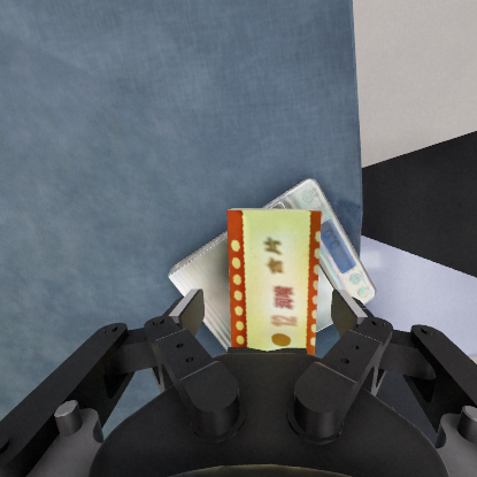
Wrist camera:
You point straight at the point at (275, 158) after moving 1 cm right and 9 cm up.
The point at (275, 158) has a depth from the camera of 15 cm.
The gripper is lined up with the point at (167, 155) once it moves 7 cm left and 10 cm up.
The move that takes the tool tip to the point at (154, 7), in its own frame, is 7 cm left, 18 cm up and 3 cm forward.
